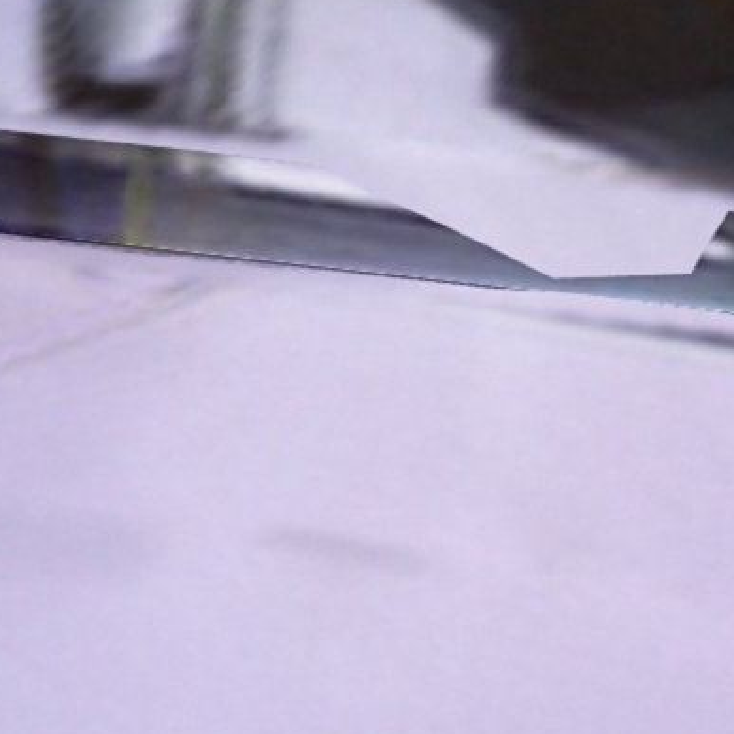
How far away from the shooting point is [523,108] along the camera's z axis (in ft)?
2.277

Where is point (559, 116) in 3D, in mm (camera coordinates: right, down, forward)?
(35, -46, 693)

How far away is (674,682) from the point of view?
65.2 centimetres

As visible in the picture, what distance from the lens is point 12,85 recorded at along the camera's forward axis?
70.2cm

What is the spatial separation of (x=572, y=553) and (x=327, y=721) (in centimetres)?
5.2

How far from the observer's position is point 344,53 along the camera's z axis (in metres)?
0.700

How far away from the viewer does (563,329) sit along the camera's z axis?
0.679 meters

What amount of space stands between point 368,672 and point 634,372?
7.3 centimetres

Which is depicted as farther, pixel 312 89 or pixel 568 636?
pixel 312 89

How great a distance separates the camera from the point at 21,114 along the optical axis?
0.700 metres

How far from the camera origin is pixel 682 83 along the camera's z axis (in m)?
0.695

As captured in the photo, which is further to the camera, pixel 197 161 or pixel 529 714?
pixel 197 161

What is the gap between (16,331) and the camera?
27.01 inches

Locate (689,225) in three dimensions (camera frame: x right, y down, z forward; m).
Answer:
(0.058, -0.026, 0.685)

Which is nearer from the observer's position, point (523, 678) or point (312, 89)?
point (523, 678)

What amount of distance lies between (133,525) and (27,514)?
19 millimetres

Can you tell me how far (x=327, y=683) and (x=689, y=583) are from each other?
6.5 centimetres
